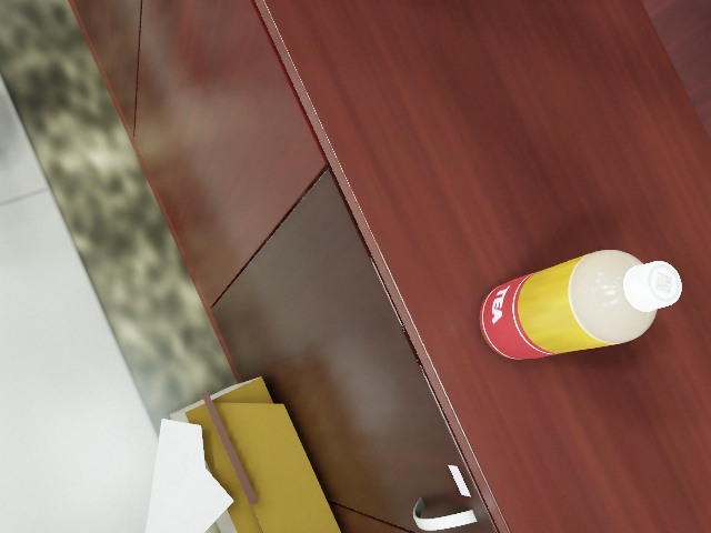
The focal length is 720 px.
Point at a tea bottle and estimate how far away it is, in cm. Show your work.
Pixel: (566, 309)
Edge pixels: (552, 266), (578, 349)
Apparent size = √((578 − 552)² + (349 − 266)²) = 87 px
Physical size ≈ 6.2 cm
Depth = focal length × physical size ÷ apparent size = 720 × 6.2 ÷ 87 = 51.3 cm
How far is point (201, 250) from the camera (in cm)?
125.7
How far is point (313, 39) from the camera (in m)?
0.618
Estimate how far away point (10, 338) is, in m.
1.358
